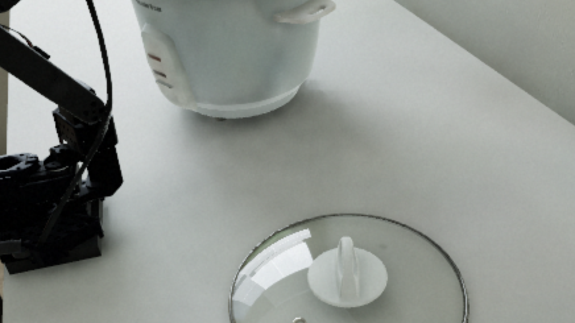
How much depth separates the glass lid @ (389, 270) from the white rice cooker @ (216, 40) in cm? Roughly is fine. Return JSON. -> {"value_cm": 13}
What's the range from the camera to pixel (426, 66) in cm? Roughly is fine. Return JSON. -> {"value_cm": 81}
Who's farther from the camera here, pixel (160, 30) or pixel (492, 78)? Return JSON. -> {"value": "pixel (492, 78)"}
How much distance separates the camera from pixel (28, 104) in cm? Roughly is fine. Return JSON. -> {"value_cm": 79}
the depth at pixel (446, 57) in cm? Roughly is fine. Return JSON. -> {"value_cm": 83}
How far into the scene is pixel (201, 90), counting from the camera in cm? Roughly is fine. Return JSON. -> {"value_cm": 67}
